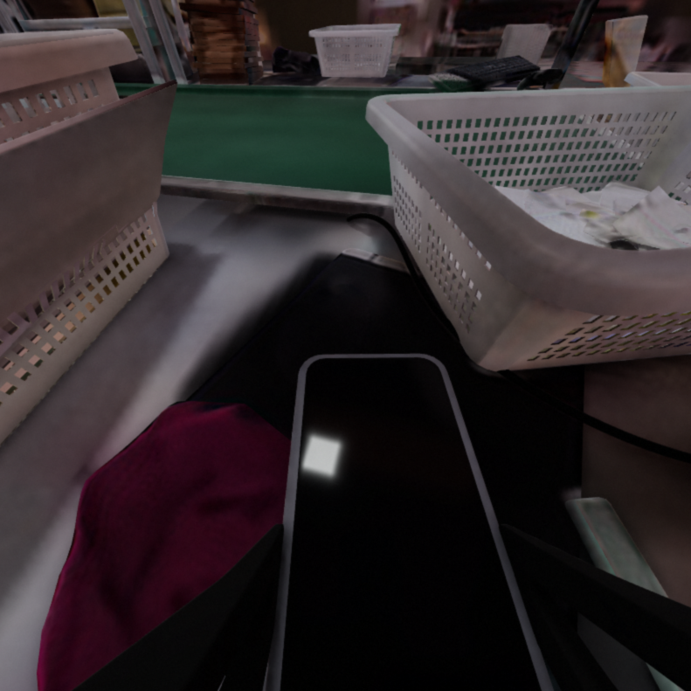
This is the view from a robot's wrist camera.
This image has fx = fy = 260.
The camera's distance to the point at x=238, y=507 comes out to 12.3 cm.
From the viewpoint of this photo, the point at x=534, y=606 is 7.9 cm away.
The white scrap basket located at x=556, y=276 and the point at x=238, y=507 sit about 16.0 cm from each other.
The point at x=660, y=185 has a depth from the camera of 34.1 cm.
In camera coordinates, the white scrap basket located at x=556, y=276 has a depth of 8.7 cm.
